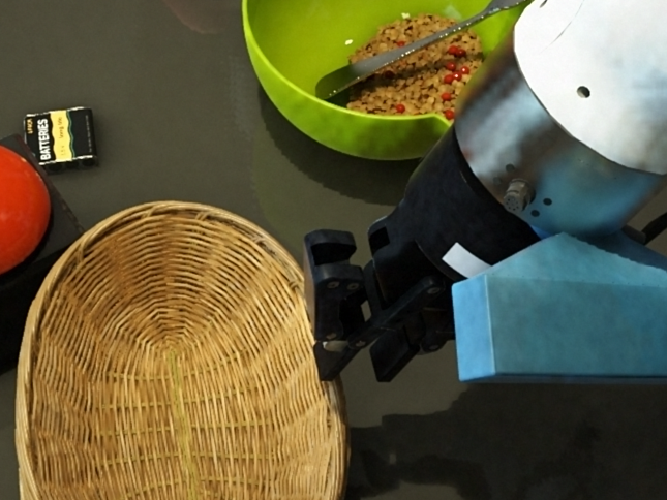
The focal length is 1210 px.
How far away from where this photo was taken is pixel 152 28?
860mm

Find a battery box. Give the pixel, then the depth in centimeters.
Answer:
[50, 135], 79.2 centimeters

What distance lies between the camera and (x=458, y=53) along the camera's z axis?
810 mm

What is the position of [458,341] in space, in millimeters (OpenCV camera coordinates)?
(46, 34, 449)

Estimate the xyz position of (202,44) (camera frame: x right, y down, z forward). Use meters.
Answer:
(-0.093, -0.145, 0.852)

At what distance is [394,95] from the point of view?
80.4cm

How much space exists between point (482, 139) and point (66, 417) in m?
0.288

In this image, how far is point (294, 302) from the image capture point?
0.653m

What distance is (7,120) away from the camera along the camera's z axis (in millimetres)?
813

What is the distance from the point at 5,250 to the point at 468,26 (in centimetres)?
32.9

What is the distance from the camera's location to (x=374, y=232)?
1.775ft

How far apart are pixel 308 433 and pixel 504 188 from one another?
0.713ft

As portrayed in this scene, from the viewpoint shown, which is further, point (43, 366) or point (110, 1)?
point (110, 1)

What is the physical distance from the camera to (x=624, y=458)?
687 mm

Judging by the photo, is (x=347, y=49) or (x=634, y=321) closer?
(x=634, y=321)

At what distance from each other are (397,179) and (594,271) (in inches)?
13.10

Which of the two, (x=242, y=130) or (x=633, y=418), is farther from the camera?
(x=242, y=130)

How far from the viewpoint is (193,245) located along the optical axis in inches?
26.63

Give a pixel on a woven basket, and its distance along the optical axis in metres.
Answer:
(179,463), 0.647 metres
